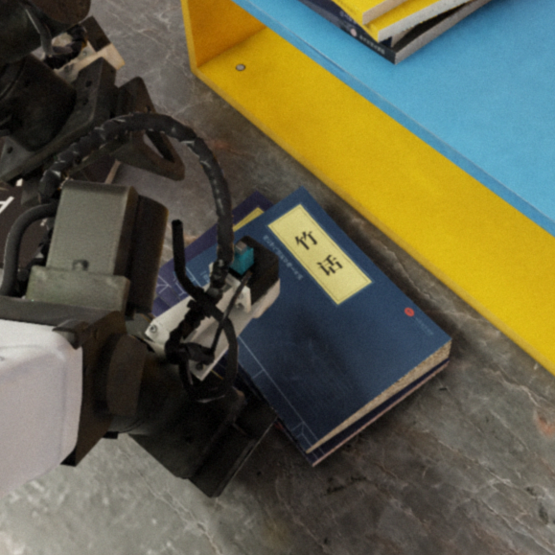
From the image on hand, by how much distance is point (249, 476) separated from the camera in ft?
1.774

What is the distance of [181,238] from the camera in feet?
1.429

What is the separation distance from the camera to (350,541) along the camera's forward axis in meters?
0.516

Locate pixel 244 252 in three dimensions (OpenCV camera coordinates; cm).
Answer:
(-2.1, -1.6, 46.4)

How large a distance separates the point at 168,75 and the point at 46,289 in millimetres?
461

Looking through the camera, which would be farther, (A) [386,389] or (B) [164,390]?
(A) [386,389]

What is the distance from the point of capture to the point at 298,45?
1.945 ft

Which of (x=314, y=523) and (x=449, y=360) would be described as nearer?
(x=314, y=523)

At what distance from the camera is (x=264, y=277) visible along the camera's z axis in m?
0.481

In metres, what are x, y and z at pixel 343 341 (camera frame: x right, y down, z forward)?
(0.048, 0.047, 0.552)

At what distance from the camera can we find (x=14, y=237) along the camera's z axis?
1.222 feet

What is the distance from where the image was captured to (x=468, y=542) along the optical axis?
515 mm

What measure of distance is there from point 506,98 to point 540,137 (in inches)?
1.66

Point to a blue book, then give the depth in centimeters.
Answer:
(317,454), 52.7 centimeters

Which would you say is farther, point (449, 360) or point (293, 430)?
point (449, 360)

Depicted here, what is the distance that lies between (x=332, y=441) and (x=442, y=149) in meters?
0.219

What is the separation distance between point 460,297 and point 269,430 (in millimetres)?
193

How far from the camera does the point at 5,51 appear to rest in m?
0.436
